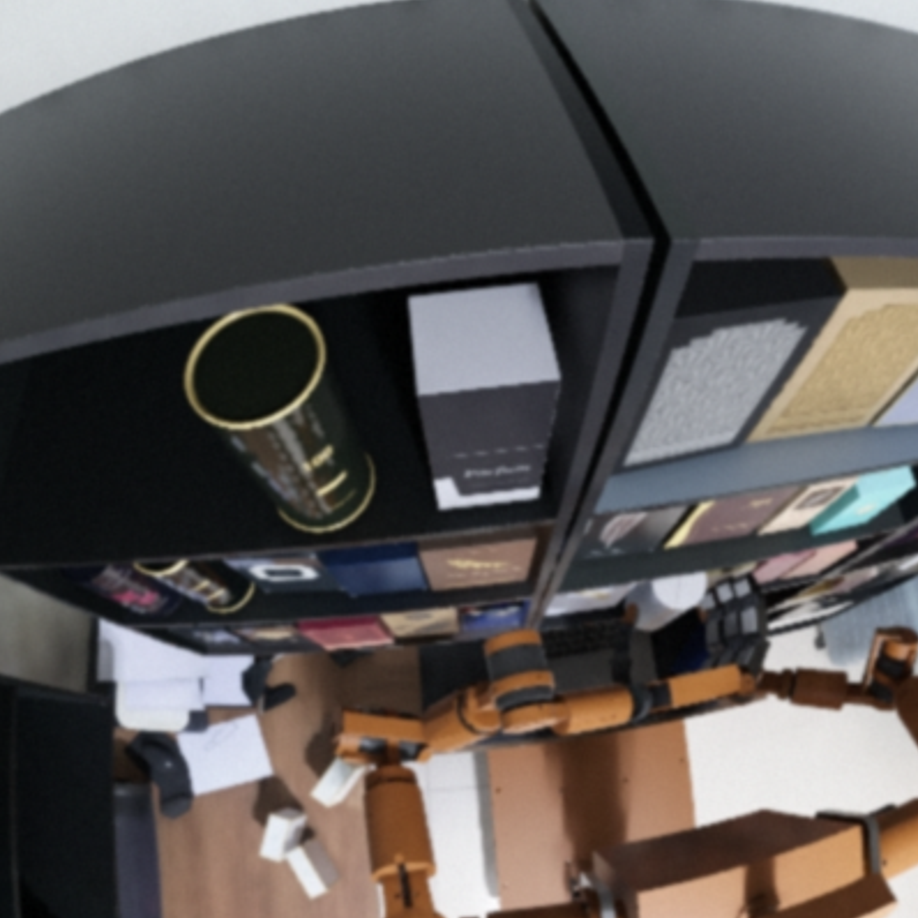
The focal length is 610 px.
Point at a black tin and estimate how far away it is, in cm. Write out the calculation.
Location: (312, 450)
Edges: (226, 443), (343, 397)
Apparent size = sqrt((343 - 226)^2 + (443 - 397)^2) = 126 px
Actual size: about 8.0 cm
Distance from the camera = focal length * actual size / apparent size = 610 * 8.0 / 126 = 38.7 cm
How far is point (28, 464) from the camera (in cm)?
54.7
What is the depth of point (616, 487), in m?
0.47
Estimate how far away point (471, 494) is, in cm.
45.2
